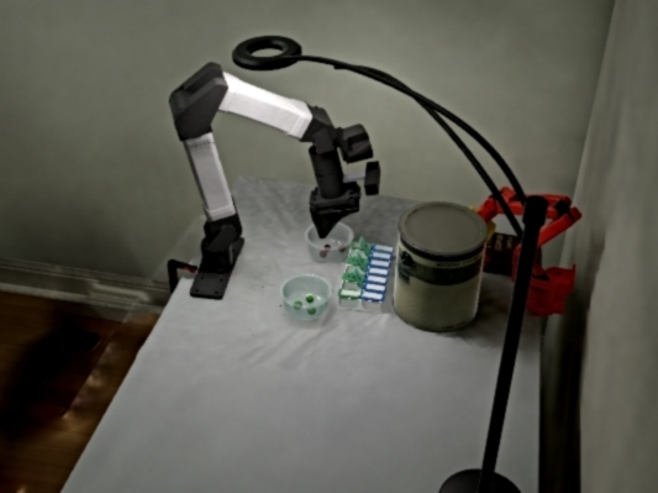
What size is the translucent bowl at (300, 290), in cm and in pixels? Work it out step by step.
Real size ≈ 10.2 cm
Opposite edges: (284, 304), (331, 288)
Apparent size = √((331 - 284)² + (304 - 288)²) = 50 px
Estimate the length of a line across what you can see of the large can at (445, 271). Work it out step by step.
Real size ≈ 16.2 cm
Opposite edges: (396, 266), (481, 275)
Apparent size = √((481 - 396)² + (275 - 266)²) = 85 px
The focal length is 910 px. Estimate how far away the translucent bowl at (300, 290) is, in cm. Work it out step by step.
Depth = focal length · real size / apparent size = 910 · 10.2 / 50 = 185.6 cm
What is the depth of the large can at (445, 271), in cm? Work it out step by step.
Depth = focal length · real size / apparent size = 910 · 16.2 / 85 = 173.4 cm
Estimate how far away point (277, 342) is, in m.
1.734
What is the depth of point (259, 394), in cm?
162.6
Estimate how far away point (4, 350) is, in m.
2.745
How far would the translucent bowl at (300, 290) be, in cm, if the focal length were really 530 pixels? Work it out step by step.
Depth = focal length · real size / apparent size = 530 · 10.2 / 50 = 108.1 cm
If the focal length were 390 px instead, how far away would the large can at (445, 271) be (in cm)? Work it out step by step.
Depth = focal length · real size / apparent size = 390 · 16.2 / 85 = 74.3 cm
